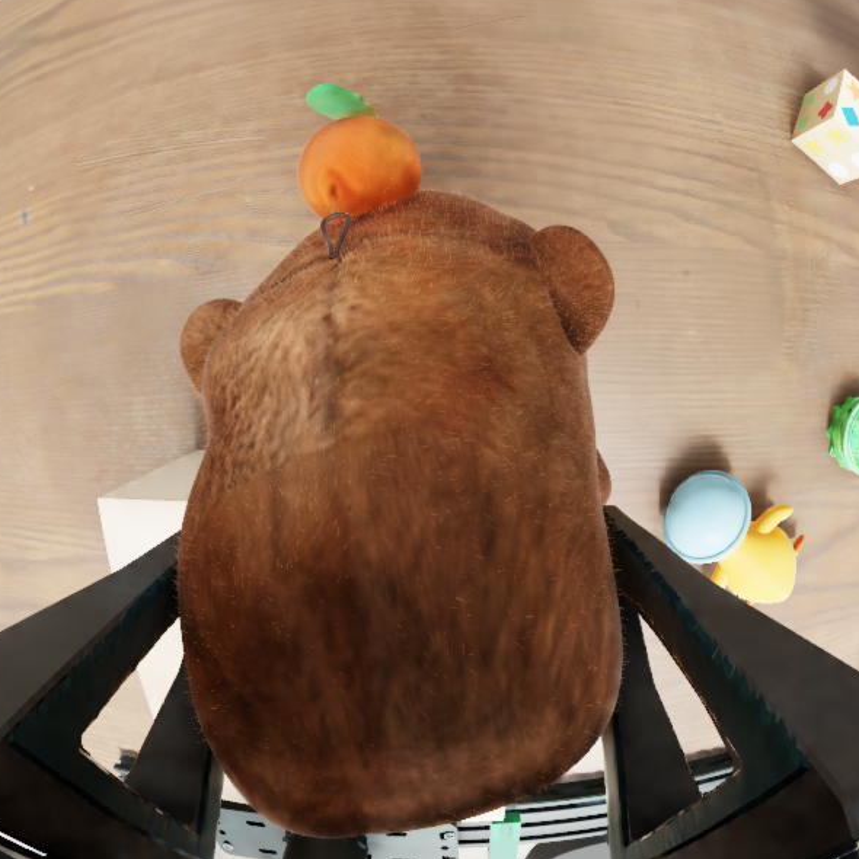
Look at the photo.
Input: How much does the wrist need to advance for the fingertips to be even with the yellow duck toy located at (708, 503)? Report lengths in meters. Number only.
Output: 0.109
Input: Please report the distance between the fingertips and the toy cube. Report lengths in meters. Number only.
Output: 0.335
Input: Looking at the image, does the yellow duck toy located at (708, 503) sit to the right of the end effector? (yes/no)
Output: yes
